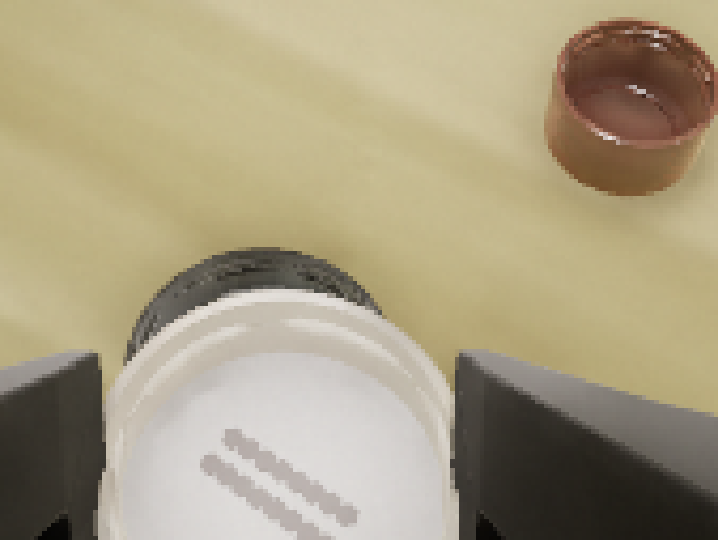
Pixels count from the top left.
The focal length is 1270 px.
(1) how far is it the spot at x=40, y=482 to the dark red bottle cap at x=622, y=121
Answer in centimeters. A rough figure will do.
Solution: 18
(2) So how much further back is the dark red bottle cap at x=622, y=121 than the spot at x=108, y=418, then? Answer in centimeters. A rough figure will do.
Solution: 14
(3) Does the spot at x=320, y=282 lie farther from the camera than the spot at x=40, y=482?
Solution: yep
(4) How far from the camera would you say the spot at x=36, y=444 is? Answer in centimeters. A rough figure will do.
Solution: 8
